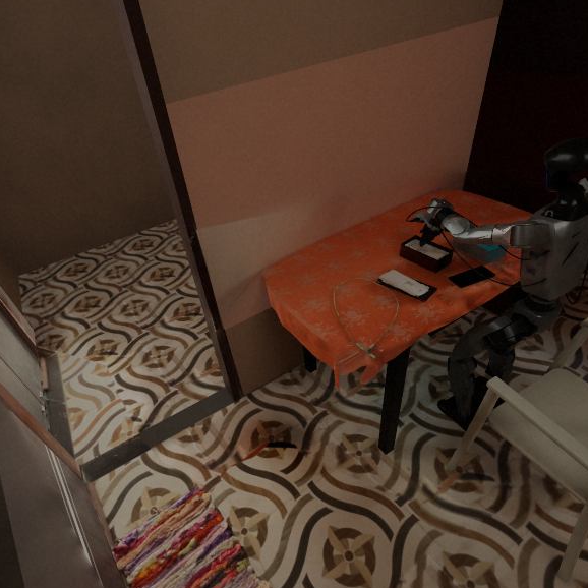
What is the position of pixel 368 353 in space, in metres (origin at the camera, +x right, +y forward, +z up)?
(0.237, 1.229, -0.200)

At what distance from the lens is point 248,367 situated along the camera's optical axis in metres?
1.976

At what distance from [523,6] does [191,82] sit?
4.752 ft

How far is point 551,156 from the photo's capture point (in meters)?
1.126

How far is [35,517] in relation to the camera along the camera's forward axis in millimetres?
980

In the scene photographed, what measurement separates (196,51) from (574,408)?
1724 mm

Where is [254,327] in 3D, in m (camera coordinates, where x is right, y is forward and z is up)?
(-0.202, 1.854, -0.173)

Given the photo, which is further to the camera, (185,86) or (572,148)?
(185,86)

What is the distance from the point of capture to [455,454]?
5.197 ft

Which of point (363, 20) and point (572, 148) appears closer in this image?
point (572, 148)

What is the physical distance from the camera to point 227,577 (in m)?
1.379

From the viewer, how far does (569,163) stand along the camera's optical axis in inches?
42.96

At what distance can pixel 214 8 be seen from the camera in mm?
1137

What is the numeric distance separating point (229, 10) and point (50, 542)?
5.293ft

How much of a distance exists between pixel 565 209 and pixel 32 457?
189.9cm

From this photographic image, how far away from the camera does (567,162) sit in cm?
109.5
